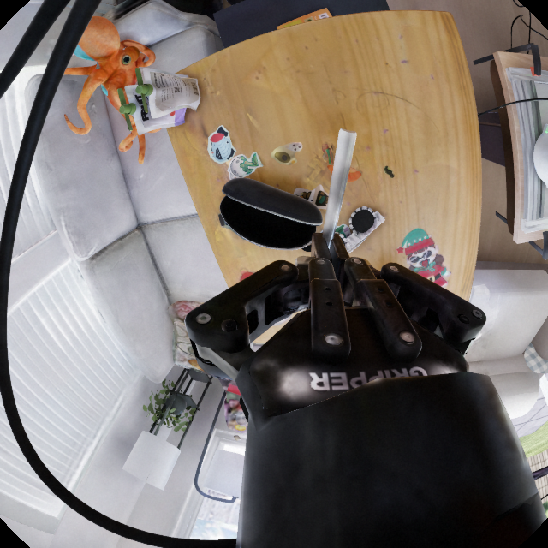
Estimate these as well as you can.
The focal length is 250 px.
The distance between the camera and the dark grey stand near 189,403 comes out to 168.7 cm.
In camera coordinates, the silver spoon near 345,150 has a depth of 10.5 cm.
From the viewpoint of this photo, the black oval case near 286,213 is 33.2 cm away.
From the lens, the sunglasses near 362,217 are about 37.2 cm away.
Straight-line distance, the dark grey stand near 189,403 to the spot at 495,252: 239.0 cm.
